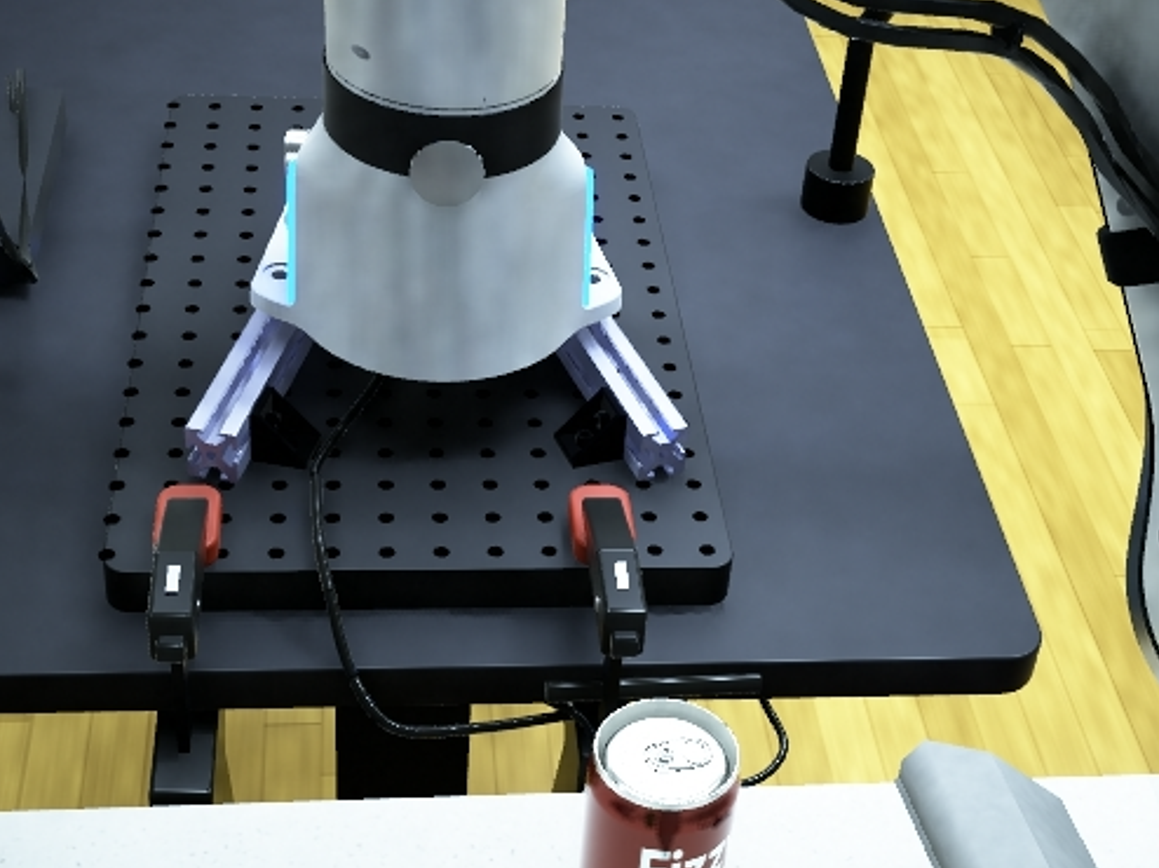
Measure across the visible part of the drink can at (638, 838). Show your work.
Physical size ≈ 5.4 cm
Edges: (582, 832), (729, 849)
Size in pixels = √((729 − 582)² + (849 − 832)²) = 148 px
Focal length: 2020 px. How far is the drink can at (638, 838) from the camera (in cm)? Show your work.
Depth = focal length × physical size ÷ size in pixels = 2020 × 5.4 ÷ 148 = 73.7 cm
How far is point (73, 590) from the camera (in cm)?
94.3
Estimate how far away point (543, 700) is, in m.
0.948
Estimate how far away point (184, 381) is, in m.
1.037
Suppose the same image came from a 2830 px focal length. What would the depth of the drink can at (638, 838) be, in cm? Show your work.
Depth = focal length × physical size ÷ size in pixels = 2830 × 5.4 ÷ 148 = 103.3 cm
